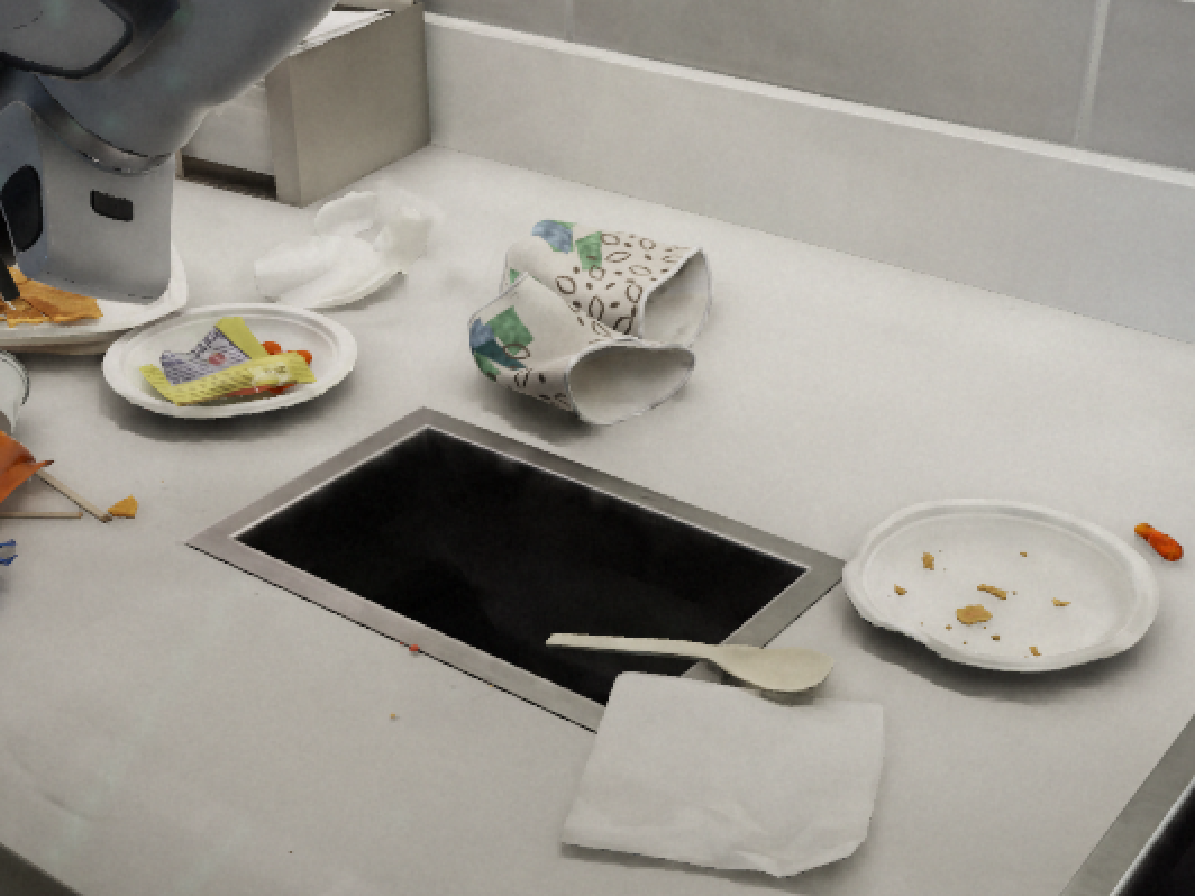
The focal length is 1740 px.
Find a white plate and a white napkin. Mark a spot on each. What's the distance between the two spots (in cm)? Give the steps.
White plate: pixel (980, 535), depth ≈ 88.9 cm
White napkin: pixel (796, 753), depth ≈ 74.5 cm
Offset in the image plane ≈ 15.0 cm
Depth offset = 88.9 − 74.5 = 14.4 cm
Distance = √(offset in the image plane² + depth offset²) = √(15.0² + 14.4²) = 20.8 cm
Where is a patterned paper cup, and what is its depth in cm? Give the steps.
Pixel: (542, 331)
Edge pixels: (476, 311), (666, 400)
Span in the image = √((666 − 476)² + (400 − 311)²) = 210 px
Real span ≈ 12.3 cm
Depth = focal length × real span ÷ span in the image = 1740 × 12.3 ÷ 210 = 101.9 cm
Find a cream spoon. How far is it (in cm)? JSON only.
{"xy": [785, 665], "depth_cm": 79.9}
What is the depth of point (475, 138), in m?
1.367
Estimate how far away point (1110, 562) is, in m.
0.855
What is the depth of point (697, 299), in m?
1.124
